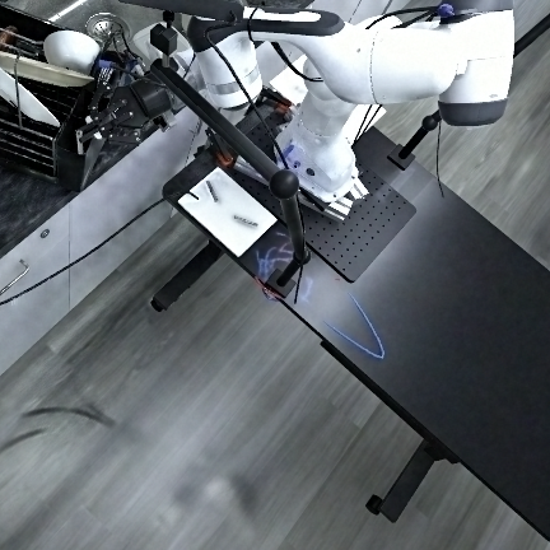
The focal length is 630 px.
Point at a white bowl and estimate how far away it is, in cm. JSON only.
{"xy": [79, 55], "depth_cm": 127.1}
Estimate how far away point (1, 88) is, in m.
1.09
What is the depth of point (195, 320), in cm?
220.8
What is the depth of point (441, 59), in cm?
89.7
